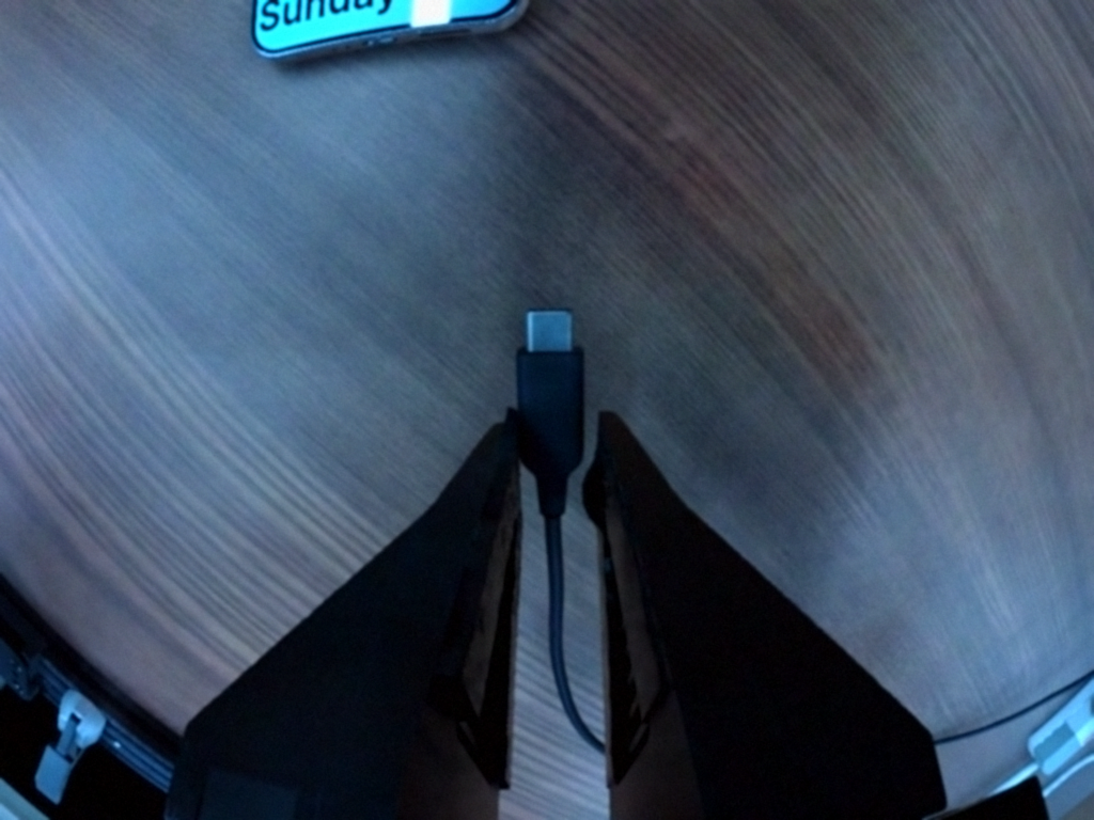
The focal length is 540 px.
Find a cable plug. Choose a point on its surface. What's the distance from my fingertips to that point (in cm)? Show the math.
Where the fingertips would meet: pixel (551, 441), depth ~ 10.1 cm
Cable plug: pixel (551, 454), depth ~ 10.0 cm
Forward = object depth - fingertip depth = 10.0 - 10.1 = -0.1 cm
Right of the fingertips ~ 0.0 cm
Down from the fingertips ~ 0.2 cm
Distance = sqrt(forward**2 + right**2 + down**2) = sqrt((-0.1)**2 + 0.0**2 + 0.2**2) = 0.2 cm
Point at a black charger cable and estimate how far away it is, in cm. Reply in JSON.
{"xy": [558, 556], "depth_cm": 10.9}
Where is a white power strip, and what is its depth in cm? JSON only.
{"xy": [1075, 722], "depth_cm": 18.6}
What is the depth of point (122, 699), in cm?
20.6
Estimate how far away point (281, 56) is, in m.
0.101
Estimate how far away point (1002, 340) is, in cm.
12.7
